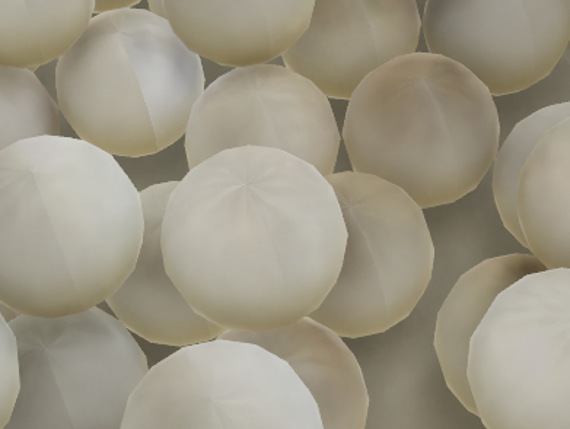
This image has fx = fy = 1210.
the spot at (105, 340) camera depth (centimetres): 26.3
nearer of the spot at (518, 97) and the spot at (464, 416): spot at (464, 416)
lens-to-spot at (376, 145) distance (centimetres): 29.0
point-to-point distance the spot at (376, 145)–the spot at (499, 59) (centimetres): 4.3
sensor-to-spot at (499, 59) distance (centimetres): 30.7
